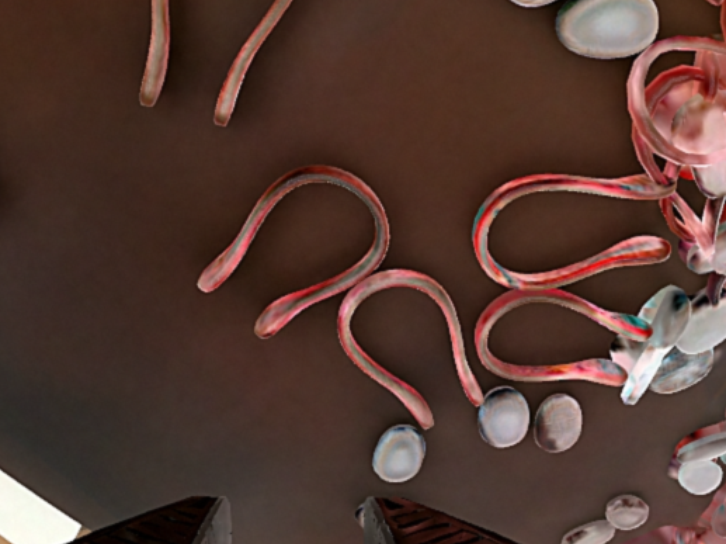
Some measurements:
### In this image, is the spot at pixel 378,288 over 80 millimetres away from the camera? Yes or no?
yes

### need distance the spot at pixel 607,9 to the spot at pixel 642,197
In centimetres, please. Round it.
3 centimetres

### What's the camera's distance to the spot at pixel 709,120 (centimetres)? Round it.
9 centimetres

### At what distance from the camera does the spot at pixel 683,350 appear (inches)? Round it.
5 inches

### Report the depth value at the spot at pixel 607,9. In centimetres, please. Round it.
8 centimetres

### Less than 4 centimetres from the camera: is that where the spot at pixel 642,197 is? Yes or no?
no

